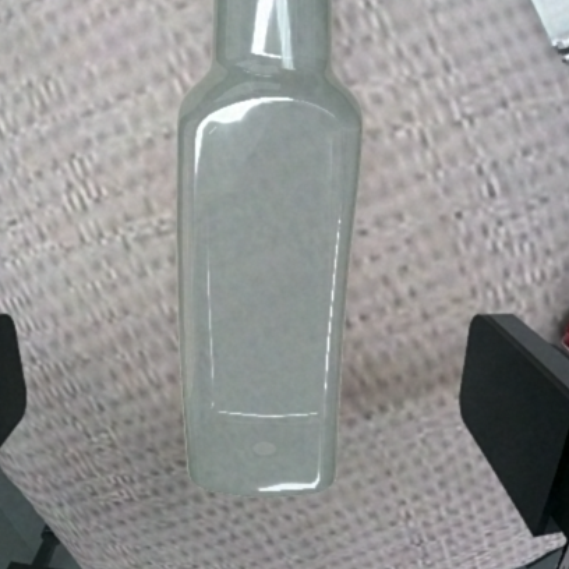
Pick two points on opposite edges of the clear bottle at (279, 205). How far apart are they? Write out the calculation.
True span ≈ 5.4 cm
Edge pixels: (175, 205), (356, 205)
Span in the image = 356 − 175 = 181 px
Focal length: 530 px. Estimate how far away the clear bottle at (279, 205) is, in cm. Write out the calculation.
Depth = focal length × true span / span in the image = 530 × 5.4 / 181 = 15.8 cm
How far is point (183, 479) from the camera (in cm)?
24.7
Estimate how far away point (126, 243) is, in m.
0.215
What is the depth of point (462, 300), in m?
0.221
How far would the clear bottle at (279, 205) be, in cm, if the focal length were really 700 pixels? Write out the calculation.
Depth = focal length × true span / span in the image = 700 × 5.4 / 181 = 20.9 cm
